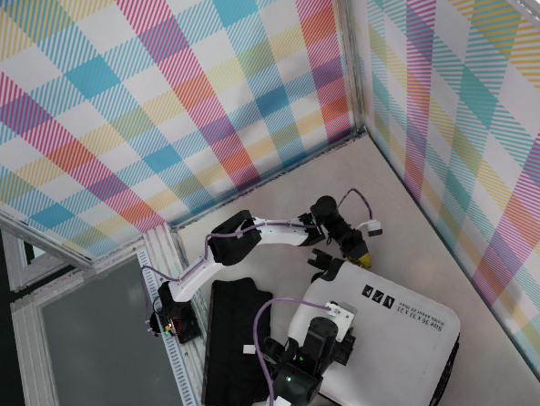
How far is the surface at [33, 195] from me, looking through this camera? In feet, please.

about 4.1 feet

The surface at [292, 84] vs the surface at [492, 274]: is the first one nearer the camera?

no

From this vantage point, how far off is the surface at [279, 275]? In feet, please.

about 4.7 feet

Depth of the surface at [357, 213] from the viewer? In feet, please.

about 4.8 feet

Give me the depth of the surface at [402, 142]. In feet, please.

about 4.3 feet

